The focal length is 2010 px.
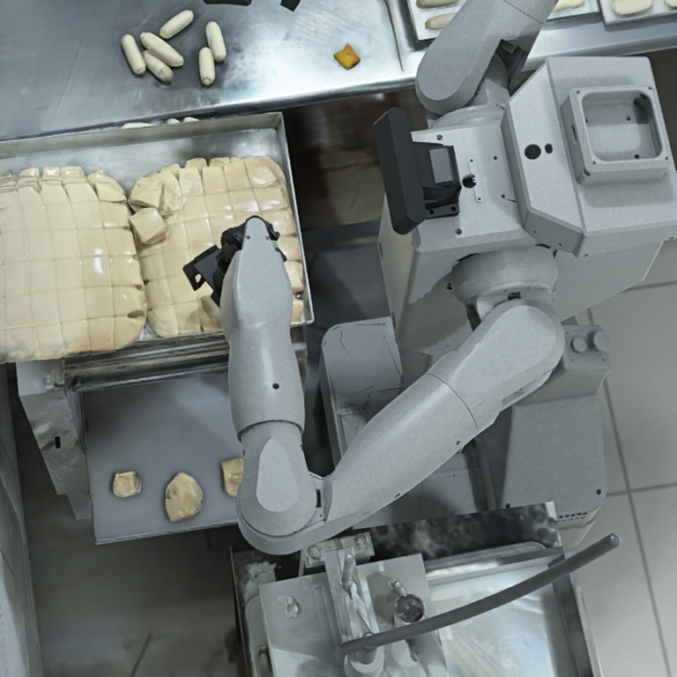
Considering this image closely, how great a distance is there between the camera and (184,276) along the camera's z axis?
127.49 inches

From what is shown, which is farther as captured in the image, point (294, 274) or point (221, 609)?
point (221, 609)

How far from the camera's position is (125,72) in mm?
3743

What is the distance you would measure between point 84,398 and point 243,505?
93.3 centimetres

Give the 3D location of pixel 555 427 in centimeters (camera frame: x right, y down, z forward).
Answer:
(41.8, 17.0, 385.5)

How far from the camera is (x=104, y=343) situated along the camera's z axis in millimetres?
3176

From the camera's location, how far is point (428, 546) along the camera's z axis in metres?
3.473

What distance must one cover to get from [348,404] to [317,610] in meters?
0.975

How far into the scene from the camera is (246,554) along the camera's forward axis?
345.7 cm

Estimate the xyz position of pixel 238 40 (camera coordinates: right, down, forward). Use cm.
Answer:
(-18.8, -56.1, 377.3)

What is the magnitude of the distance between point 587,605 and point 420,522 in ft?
2.752

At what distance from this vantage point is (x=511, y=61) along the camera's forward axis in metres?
3.050

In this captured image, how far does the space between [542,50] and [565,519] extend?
2.992 ft

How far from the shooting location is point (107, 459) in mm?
3584

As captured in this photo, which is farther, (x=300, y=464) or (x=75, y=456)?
(x=75, y=456)

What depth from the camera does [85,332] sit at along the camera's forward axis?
316.8 cm

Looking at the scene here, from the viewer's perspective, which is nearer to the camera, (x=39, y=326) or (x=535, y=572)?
(x=39, y=326)
